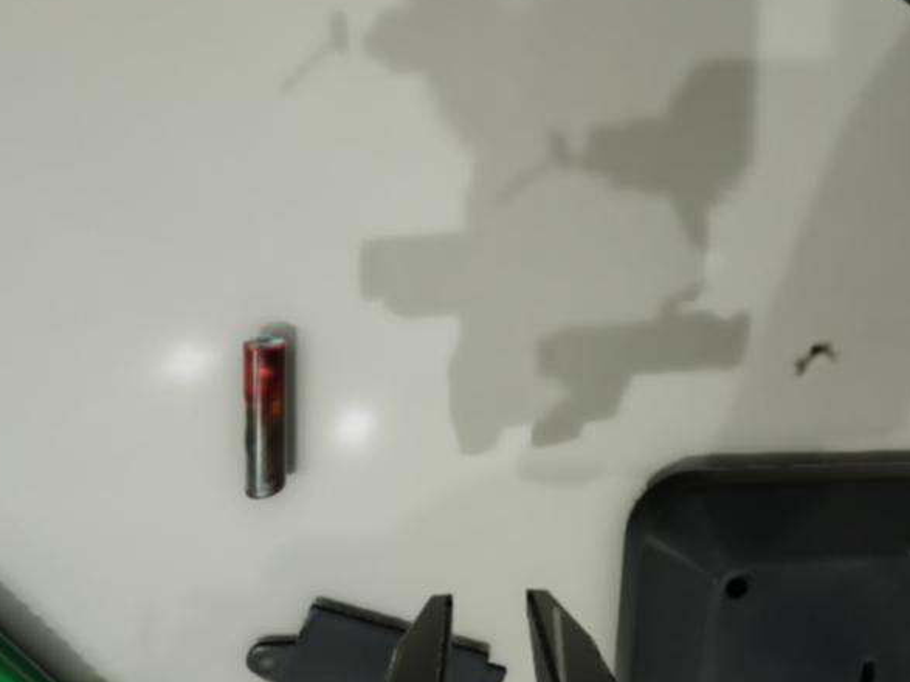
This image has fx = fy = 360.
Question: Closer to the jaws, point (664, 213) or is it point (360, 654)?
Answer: Point (360, 654)

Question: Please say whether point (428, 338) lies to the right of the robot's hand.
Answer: No

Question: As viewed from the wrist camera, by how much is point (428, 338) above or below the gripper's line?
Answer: 5.3 centimetres up

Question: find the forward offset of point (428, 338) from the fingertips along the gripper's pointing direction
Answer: 3.3 centimetres

